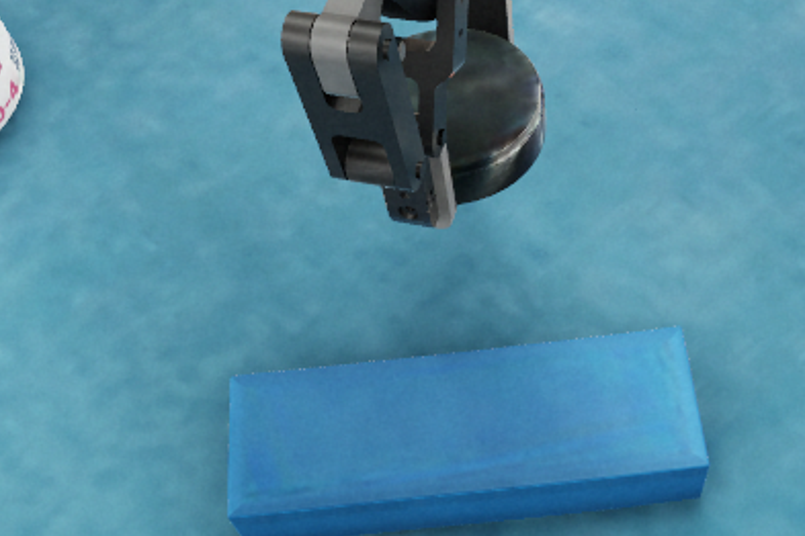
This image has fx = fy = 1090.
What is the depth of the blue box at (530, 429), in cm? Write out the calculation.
Actual size ≈ 15.9 cm
Endpoints: (227, 464), (698, 411)
Size in pixels = √((698 - 227)² + (464 - 411)²) = 474 px
Depth = focal length · actual size / size in pixels = 1090 · 15.9 / 474 = 36.6 cm
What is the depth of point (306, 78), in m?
0.264
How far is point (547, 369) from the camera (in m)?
0.375
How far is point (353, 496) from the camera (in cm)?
35.9
